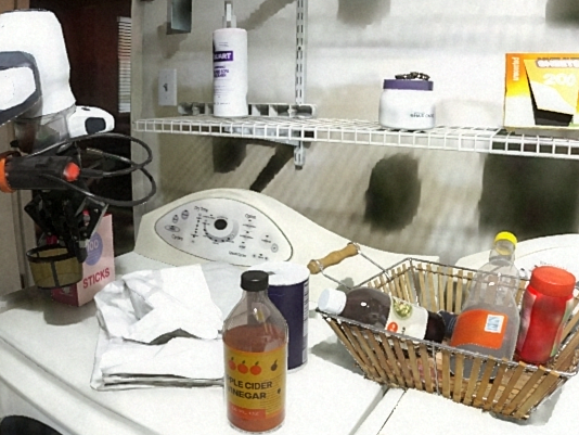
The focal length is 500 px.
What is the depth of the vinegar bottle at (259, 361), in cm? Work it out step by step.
True span ≈ 6.8 cm
Edge pixels: (223, 361), (287, 361)
Apparent span = 287 − 223 = 64 px
Depth = focal length × true span / apparent span = 500 × 6.8 / 64 = 53.1 cm
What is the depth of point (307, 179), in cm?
125.9
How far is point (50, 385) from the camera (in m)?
0.611
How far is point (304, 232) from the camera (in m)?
0.954
